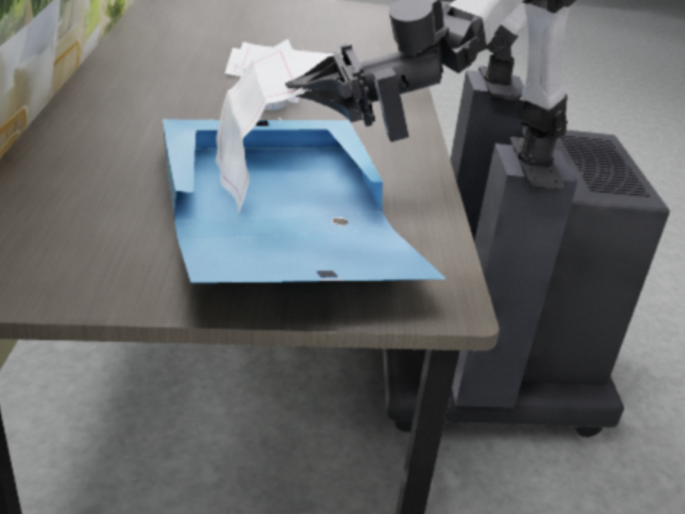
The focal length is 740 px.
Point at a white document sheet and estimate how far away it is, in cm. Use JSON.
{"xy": [258, 91], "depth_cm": 105.3}
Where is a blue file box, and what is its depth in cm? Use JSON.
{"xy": [316, 186], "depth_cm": 123.3}
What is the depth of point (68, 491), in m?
1.517
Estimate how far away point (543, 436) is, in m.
1.872
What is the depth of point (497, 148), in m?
1.499
